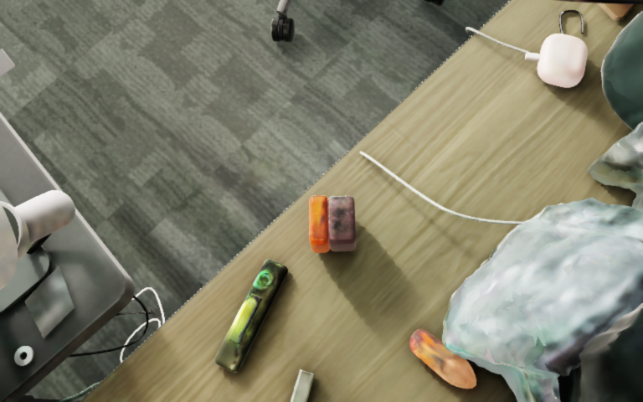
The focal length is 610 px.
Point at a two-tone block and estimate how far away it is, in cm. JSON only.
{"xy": [331, 230], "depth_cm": 56.7}
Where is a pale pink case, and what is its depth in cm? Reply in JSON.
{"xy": [571, 58], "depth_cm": 63.4}
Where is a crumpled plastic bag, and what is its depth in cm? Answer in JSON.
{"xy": [593, 286], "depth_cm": 48.5}
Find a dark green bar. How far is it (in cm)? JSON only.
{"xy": [262, 304], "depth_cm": 59.0}
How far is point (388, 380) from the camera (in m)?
0.568
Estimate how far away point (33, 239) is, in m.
0.560
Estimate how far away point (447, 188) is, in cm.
62.5
